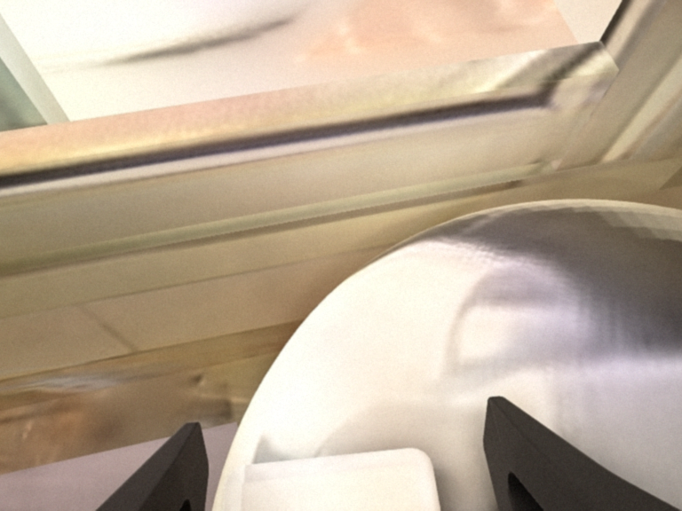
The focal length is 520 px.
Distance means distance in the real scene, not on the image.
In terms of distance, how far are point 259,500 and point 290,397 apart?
0.154ft

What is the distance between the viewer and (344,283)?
18.8 centimetres

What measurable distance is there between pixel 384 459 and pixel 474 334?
0.048m

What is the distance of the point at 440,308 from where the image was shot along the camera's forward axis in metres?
0.153

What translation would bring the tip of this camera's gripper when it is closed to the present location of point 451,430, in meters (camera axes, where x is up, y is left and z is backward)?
(-0.005, -0.026, -0.015)

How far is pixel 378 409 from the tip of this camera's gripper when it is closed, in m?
0.026

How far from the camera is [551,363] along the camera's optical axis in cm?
13.3

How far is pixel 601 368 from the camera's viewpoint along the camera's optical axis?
0.131 metres

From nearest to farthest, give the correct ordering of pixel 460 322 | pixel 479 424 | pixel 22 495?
pixel 479 424 → pixel 460 322 → pixel 22 495

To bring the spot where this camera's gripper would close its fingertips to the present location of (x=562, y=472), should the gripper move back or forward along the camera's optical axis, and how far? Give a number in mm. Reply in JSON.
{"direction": "back", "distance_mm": 35}

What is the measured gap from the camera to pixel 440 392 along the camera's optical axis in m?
0.134

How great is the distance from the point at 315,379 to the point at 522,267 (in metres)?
0.071

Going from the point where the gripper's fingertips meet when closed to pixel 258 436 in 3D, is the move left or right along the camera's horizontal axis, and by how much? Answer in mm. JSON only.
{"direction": "left", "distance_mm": 24}

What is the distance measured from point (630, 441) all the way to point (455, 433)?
0.039m

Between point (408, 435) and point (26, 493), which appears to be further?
point (26, 493)

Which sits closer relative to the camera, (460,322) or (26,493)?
(460,322)

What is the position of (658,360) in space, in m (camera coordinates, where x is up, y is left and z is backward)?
(-0.026, -0.080, -0.131)

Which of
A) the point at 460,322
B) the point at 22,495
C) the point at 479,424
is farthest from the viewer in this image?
the point at 22,495

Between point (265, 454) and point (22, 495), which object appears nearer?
point (265, 454)

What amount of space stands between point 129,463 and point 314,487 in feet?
0.969

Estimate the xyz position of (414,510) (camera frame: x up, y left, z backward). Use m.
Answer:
(-0.051, -0.015, -0.104)

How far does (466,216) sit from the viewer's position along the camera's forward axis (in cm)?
20.2

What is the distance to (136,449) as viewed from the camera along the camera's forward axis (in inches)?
14.01

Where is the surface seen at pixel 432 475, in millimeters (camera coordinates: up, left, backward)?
(-46, -19, -109)

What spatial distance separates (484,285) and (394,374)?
4.0 centimetres

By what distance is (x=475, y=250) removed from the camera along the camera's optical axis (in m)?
0.172

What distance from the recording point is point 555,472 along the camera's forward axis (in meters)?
0.078
